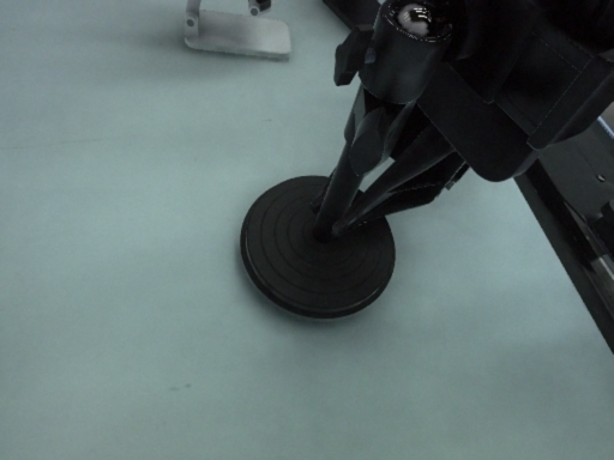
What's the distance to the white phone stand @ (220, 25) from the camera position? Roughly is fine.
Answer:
41 centimetres
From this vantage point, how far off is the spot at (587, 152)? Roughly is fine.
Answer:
42 centimetres
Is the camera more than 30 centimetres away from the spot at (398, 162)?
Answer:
no
